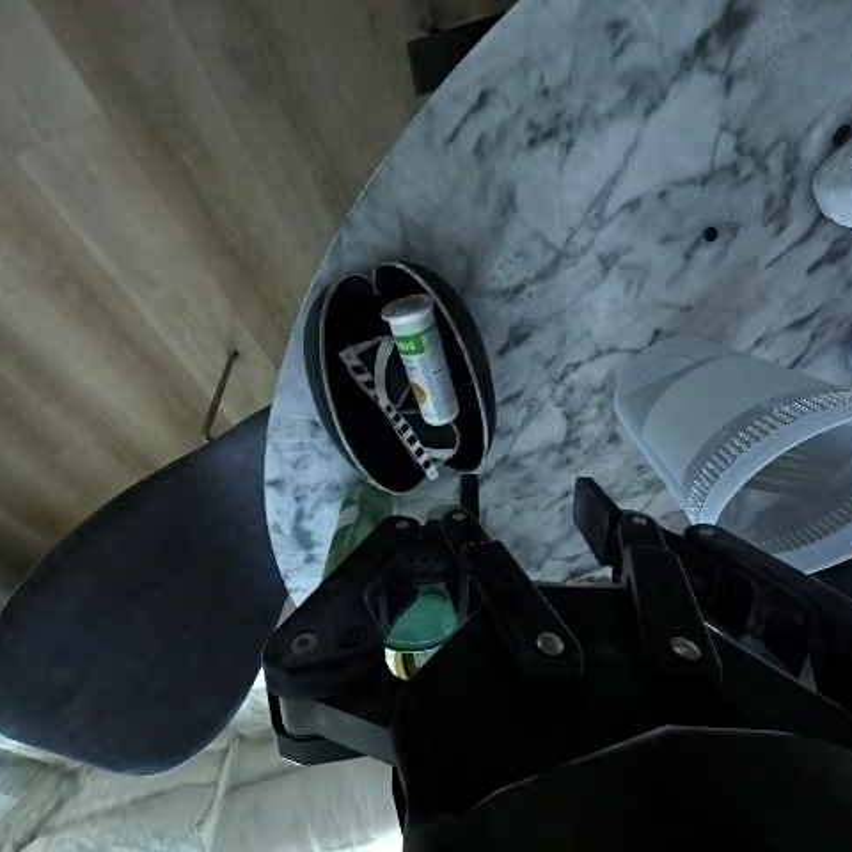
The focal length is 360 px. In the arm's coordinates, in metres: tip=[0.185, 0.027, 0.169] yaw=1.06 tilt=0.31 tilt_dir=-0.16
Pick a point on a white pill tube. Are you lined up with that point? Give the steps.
White pill tube: pixel (416, 359)
Where the gripper would land: (494, 408)
Offset right in the image ~ -0.050 m
Offset up in the image ~ 0.030 m
Image right, in the arm's axes = (cos(yaw), sin(yaw)) = (cos(1.06), sin(1.06)) = (0.489, 0.872)
Image up, in the arm's axes = (-sin(yaw), cos(yaw)) = (-0.872, 0.489)
Move = offset right * image right + offset up * image up = -0.050 * (0.489, 0.872) + 0.030 * (-0.872, 0.489) = (-0.051, -0.029) m
Goal = tip + move = (0.185, 0.027) + (-0.051, -0.029) = (0.134, -0.002) m
Length of the move = sqrt((-0.051)**2 + (-0.029)**2) = 0.059 m
Lined up (within 0.02 m)? 0.059 >= 0.02, so no
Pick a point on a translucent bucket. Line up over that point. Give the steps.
Translucent bucket: pixel (799, 490)
Where the gripper would land: (494, 408)
Offset right in the image ~ 0.190 m
Offset up in the image ~ -0.039 m
Image right, in the arm's axes = (cos(yaw), sin(yaw)) = (cos(1.06), sin(1.06)) = (0.489, 0.872)
Image up, in the arm's axes = (-sin(yaw), cos(yaw)) = (-0.872, 0.489)
Move = offset right * image right + offset up * image up = 0.190 * (0.489, 0.872) + (-0.039) * (-0.872, 0.489) = (0.127, 0.147) m
Goal = tip + move = (0.185, 0.027) + (0.127, 0.147) = (0.312, 0.174) m
Length of the move = sqrt(0.127**2 + 0.147**2) = 0.194 m
Lined up to begin with (within 0.02 m)? 0.194 >= 0.02, so no
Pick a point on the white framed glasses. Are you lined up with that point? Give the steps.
White framed glasses: pixel (384, 348)
Where the gripper would land: (494, 408)
Offset right in the image ~ -0.071 m
Offset up in the image ~ 0.032 m
Image right, in the arm's axes = (cos(yaw), sin(yaw)) = (cos(1.06), sin(1.06)) = (0.489, 0.872)
Image up, in the arm's axes = (-sin(yaw), cos(yaw)) = (-0.872, 0.489)
Move = offset right * image right + offset up * image up = -0.071 * (0.489, 0.872) + 0.032 * (-0.872, 0.489) = (-0.063, -0.046) m
Goal = tip + move = (0.185, 0.027) + (-0.063, -0.046) = (0.122, -0.019) m
Length of the move = sqrt((-0.063)**2 + (-0.046)**2) = 0.078 m
Lined up (within 0.02 m)? 0.078 >= 0.02, so no
